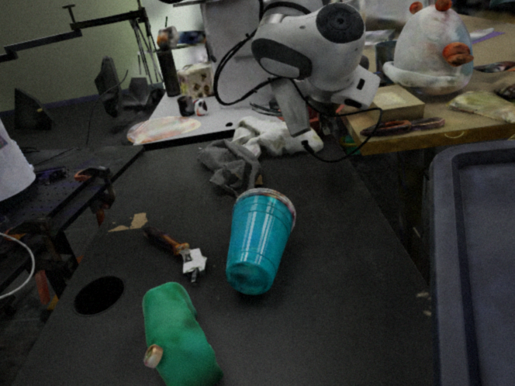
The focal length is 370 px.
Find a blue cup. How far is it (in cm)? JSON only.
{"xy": [253, 249], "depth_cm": 46.3}
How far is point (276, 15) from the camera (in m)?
0.594
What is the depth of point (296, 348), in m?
0.400
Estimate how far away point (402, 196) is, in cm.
113.8
